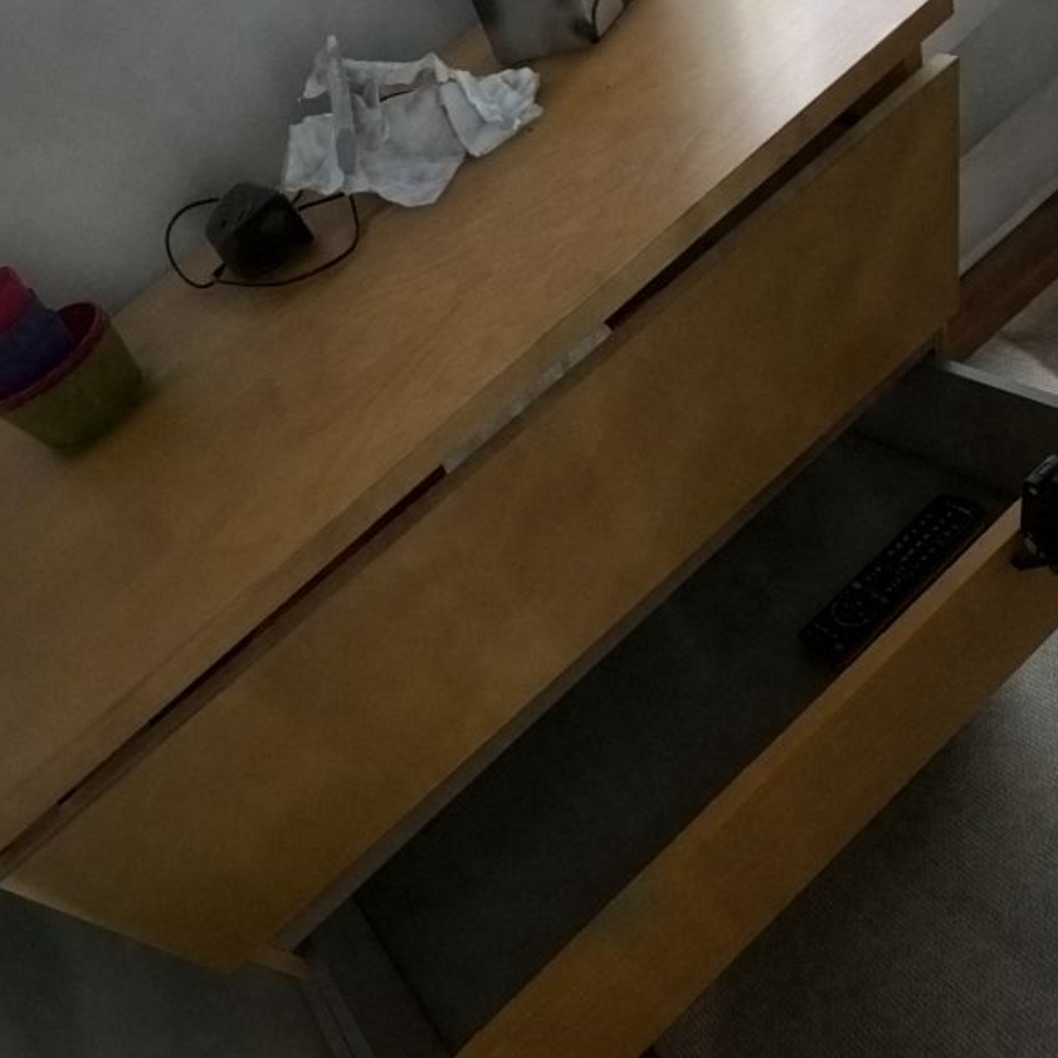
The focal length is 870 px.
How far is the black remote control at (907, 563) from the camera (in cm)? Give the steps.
True size ~ 21.8 cm
Edges: (815, 656), (971, 500)
Size in pixels = sqrt((971 - 815)**2 + (656 - 500)**2) = 221 px
Distance = focal length * true size / size in pixels = 870 * 21.8 / 221 = 85.8 cm
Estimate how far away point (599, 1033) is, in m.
0.66
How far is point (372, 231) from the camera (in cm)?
69.0
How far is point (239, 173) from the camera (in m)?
0.85
